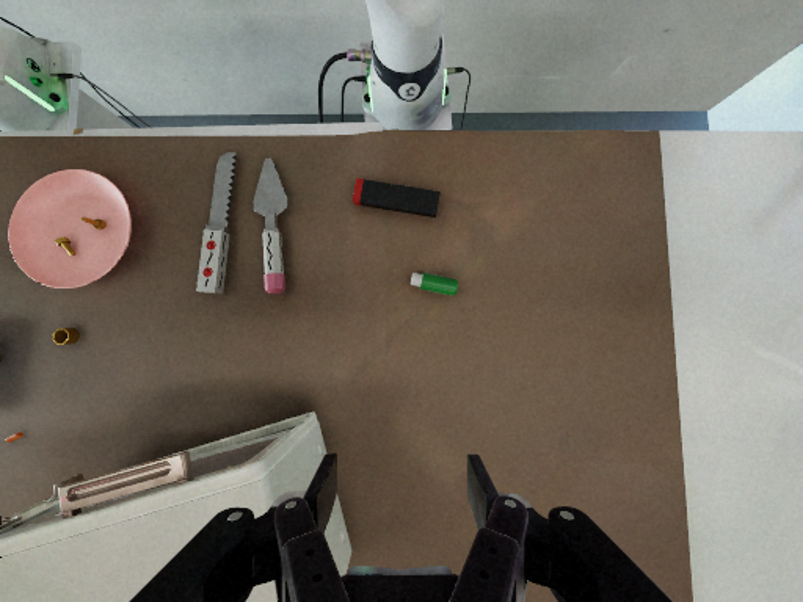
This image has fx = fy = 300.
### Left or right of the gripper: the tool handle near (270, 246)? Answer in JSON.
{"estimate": "left"}

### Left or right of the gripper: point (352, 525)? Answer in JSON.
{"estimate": "left"}

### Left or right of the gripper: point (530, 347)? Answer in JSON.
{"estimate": "right"}

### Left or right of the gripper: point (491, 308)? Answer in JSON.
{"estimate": "right"}

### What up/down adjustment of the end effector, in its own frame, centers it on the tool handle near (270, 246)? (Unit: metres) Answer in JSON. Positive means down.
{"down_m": -0.177}

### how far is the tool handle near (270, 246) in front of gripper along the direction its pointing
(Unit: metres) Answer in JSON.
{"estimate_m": 0.313}

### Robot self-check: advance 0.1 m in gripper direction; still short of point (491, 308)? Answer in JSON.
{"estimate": true}

